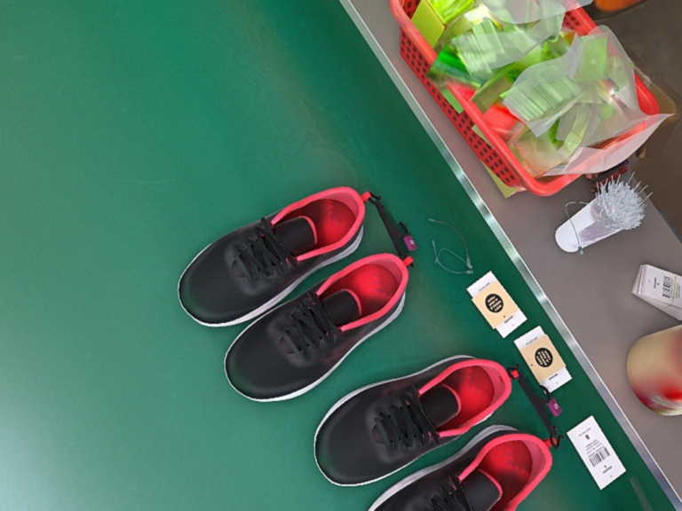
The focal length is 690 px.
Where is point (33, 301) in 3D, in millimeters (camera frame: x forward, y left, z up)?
(789, 350, -52)

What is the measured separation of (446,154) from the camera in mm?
972

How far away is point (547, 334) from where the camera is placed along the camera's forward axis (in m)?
0.932

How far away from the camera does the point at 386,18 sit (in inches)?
39.68

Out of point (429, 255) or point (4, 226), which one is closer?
point (4, 226)

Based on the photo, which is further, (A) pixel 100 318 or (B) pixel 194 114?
(B) pixel 194 114

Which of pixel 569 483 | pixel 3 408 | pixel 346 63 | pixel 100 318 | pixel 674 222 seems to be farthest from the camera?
pixel 674 222

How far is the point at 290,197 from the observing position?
2.970ft

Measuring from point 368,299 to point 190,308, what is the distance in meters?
0.221

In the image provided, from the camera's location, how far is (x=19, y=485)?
72.9 centimetres

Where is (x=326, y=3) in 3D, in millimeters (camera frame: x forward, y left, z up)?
(1015, 21, 369)

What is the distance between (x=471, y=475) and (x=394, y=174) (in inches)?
15.96

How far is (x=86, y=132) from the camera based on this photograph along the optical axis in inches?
34.12

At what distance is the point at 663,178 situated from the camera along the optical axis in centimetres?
197.8

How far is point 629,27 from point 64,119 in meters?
1.840

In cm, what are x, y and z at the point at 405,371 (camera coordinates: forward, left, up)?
(86.9, -8.1, -14.5)

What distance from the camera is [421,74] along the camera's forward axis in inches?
37.97

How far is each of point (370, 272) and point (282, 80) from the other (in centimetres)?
30.0

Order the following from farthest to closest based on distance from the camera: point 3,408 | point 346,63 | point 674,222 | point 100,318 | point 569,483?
point 674,222
point 346,63
point 569,483
point 100,318
point 3,408

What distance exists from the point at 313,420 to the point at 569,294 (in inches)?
15.26

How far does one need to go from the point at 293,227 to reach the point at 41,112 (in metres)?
0.353

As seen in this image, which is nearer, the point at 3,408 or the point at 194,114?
the point at 3,408

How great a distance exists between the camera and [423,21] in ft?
2.956
